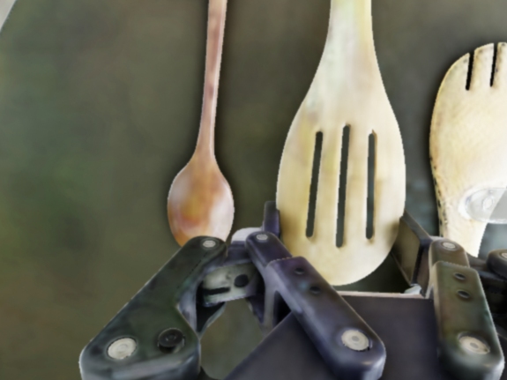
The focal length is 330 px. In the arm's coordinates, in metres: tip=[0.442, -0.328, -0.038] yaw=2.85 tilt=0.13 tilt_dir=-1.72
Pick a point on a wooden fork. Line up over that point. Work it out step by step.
Wooden fork: at (461, 128)
Going straight down, the gripper lands at: (322, 199)
Error right in the picture ≈ 0.077 m
Error up in the picture ≈ 0.049 m
Picture right, in the arm's axes = (cos(yaw), sin(yaw)) = (cos(2.85), sin(2.85)) = (-0.958, 0.287)
Picture up, in the arm's axes = (-sin(yaw), cos(yaw)) = (-0.287, -0.958)
Move = error right · picture right + error up · picture up = 0.077 · (-0.958, 0.287) + 0.049 · (-0.287, -0.958) = (-0.088, -0.025) m
Target = tip + move = (0.442, -0.328) + (-0.088, -0.025) = (0.354, -0.353) m
Distance to move = √((-0.088)² + (-0.025)²) = 0.091 m
Already lined up (within 0.02 m)? 0.091 ≥ 0.02, so no
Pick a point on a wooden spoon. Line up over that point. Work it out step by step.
Wooden spoon: at (205, 201)
Going straight down, the gripper lands at: (322, 199)
Error right in the picture ≈ -0.073 m
Error up in the picture ≈ -0.001 m
Picture right, in the arm's axes = (cos(yaw), sin(yaw)) = (cos(2.85), sin(2.85)) = (-0.958, 0.287)
Picture up, in the arm's axes = (-sin(yaw), cos(yaw)) = (-0.287, -0.958)
Move = error right · picture right + error up · picture up = -0.073 · (-0.958, 0.287) + (-0.001) · (-0.287, -0.958) = (0.070, -0.020) m
Target = tip + move = (0.442, -0.328) + (0.070, -0.020) = (0.512, -0.348) m
Distance to move = √(0.070² + (-0.020)²) = 0.073 m
Already lined up (within 0.02 m)? 0.073 ≥ 0.02, so no
